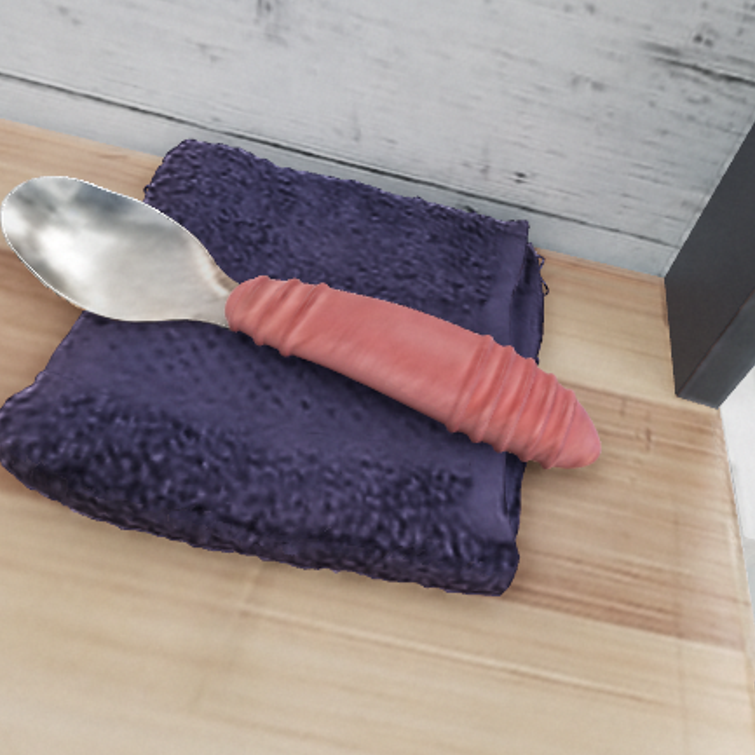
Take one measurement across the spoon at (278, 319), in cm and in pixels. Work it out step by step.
Actual size: about 13.6 cm
Opposite edges: (0, 212), (599, 443)
Size in pixels = sqrt((599 - 0)^2 + (443 - 212)^2) = 642 px
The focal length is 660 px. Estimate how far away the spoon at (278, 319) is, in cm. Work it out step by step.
Depth = focal length * actual size / size in pixels = 660 * 13.6 / 642 = 14.0 cm
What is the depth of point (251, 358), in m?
0.145
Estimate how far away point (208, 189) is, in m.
0.176
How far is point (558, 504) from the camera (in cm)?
14.8
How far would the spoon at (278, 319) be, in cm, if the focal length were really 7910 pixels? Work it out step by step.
Depth = focal length * actual size / size in pixels = 7910 * 13.6 / 642 = 167.6 cm
